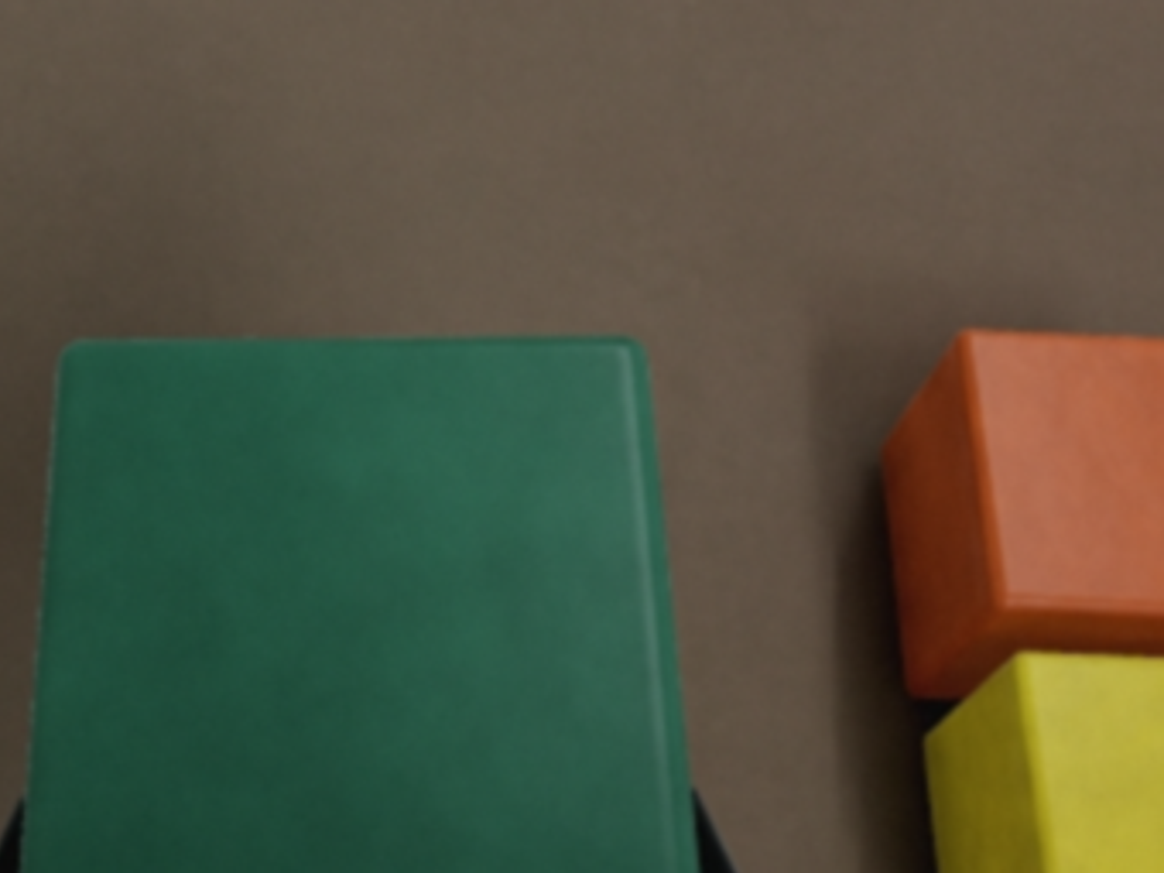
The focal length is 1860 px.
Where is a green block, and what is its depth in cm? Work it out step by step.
Location: (275, 604)
Opposite edges: (34, 692), (680, 686)
Size in the image = sqrt((680 - 34)^2 + (692 - 686)^2) = 646 px
Actual size: about 4.9 cm
Distance = focal length * actual size / size in the image = 1860 * 4.9 / 646 = 14.1 cm
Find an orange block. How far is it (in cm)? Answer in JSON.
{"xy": [1045, 522], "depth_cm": 29.6}
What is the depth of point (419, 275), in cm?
37.2
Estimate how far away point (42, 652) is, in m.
0.143
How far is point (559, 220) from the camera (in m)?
0.379
